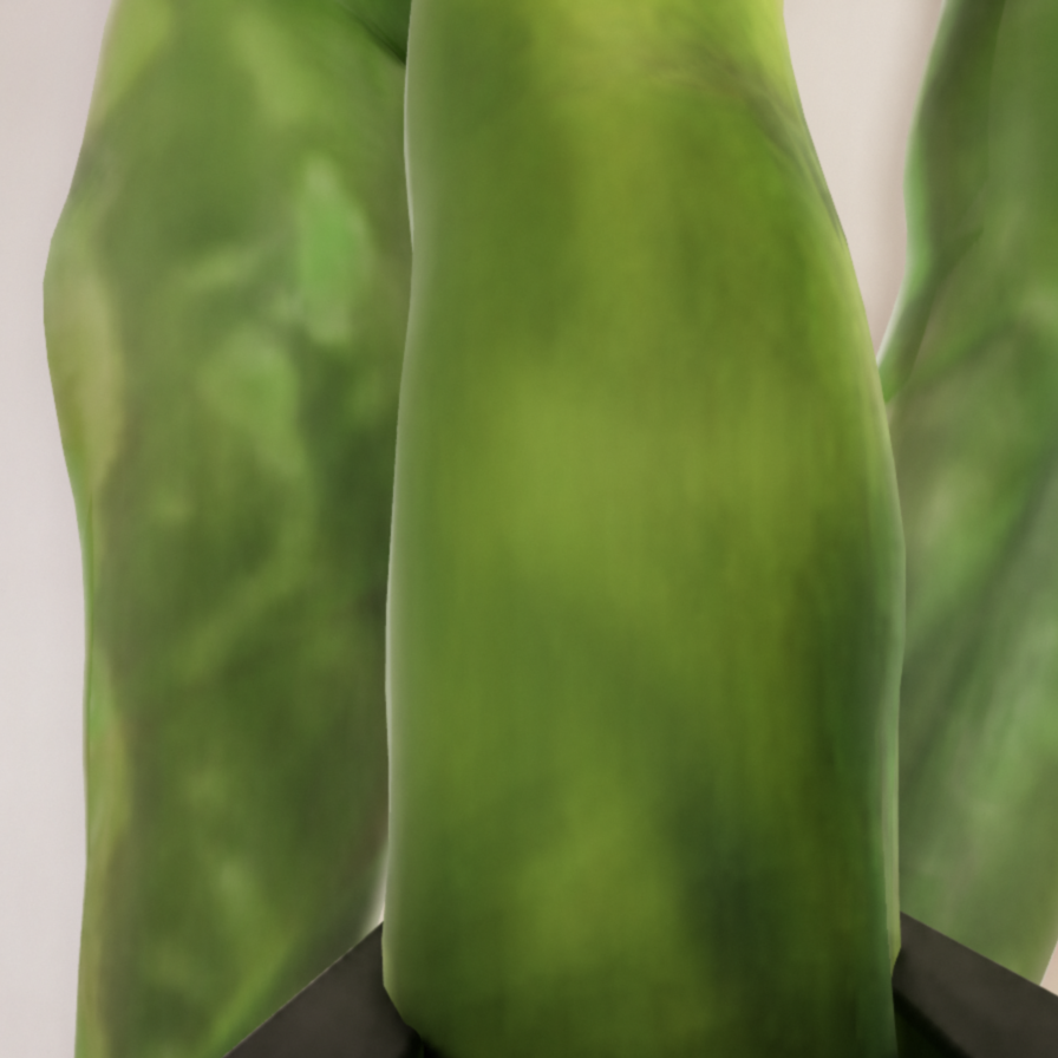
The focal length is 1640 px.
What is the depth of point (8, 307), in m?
0.191
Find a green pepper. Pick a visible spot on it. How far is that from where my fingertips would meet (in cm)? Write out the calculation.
Where the fingertips would meet: pixel (619, 971), depth ≈ 11.4 cm
Green pepper: pixel (652, 215), depth ≈ 7.8 cm
Forward = object depth − fingertip depth = 7.8 − 11.4 = -3.6 cm
Right of the fingertips ≈ -0.1 cm
Down from the fingertips ≈ -4.1 cm
Distance = √(forward² + right² + down²) = √((-3.6)² + (-0.1)² + (-4.1)²) = 5.5 cm
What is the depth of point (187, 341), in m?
0.156
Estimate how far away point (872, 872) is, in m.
0.084
